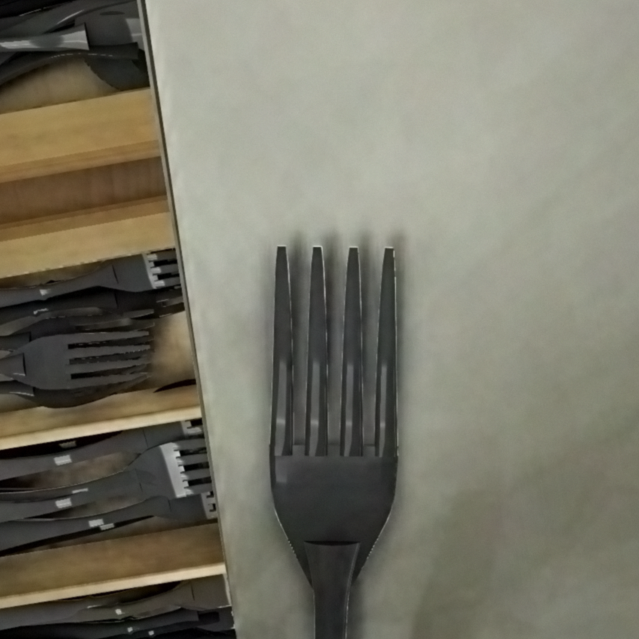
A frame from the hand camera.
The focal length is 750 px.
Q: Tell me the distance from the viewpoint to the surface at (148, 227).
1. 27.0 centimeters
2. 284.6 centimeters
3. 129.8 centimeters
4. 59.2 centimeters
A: 1
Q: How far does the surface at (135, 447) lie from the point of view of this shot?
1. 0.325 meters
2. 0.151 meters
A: 1
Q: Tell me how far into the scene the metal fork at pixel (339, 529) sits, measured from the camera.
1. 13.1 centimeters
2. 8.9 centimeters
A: 1
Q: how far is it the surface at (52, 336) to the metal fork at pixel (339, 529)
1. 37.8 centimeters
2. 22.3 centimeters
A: 2
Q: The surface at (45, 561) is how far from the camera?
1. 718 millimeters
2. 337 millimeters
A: 2
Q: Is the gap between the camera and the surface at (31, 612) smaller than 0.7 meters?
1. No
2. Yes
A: 2
